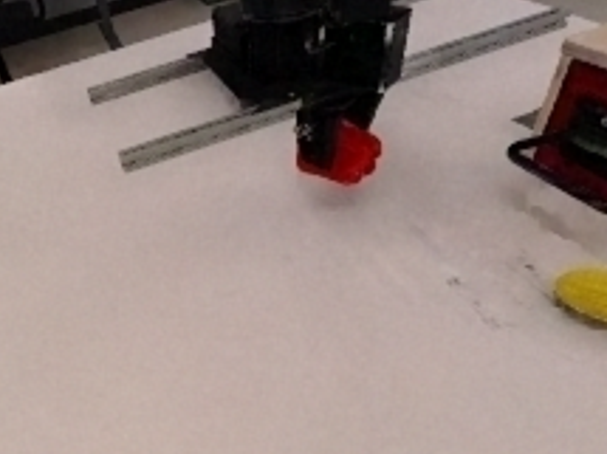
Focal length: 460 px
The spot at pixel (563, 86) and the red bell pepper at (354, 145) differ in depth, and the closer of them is the red bell pepper at (354, 145).
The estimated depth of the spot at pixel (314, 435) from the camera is 11 inches.
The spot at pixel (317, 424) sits 12 inches from the camera.
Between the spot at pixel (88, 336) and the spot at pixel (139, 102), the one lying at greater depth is the spot at pixel (139, 102).
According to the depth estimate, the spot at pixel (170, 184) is 19 inches from the camera.
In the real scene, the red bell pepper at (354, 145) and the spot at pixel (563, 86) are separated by 7 inches, point to point.
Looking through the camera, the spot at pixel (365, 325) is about 14 inches away.
